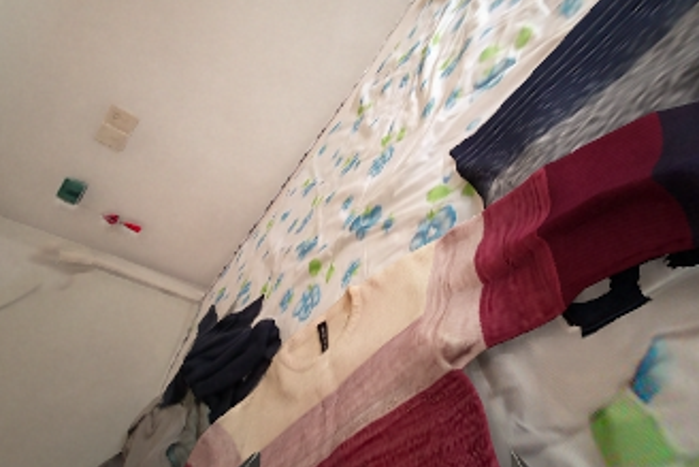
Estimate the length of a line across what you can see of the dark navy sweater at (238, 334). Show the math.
True span: about 32.1 cm
Edges: (204, 403), (258, 296)
Span in the image = sqrt((258 - 204)^2 + (403 - 296)^2) = 120 px
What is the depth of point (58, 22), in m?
1.15
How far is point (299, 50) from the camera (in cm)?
139.7
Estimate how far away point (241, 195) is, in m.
1.57
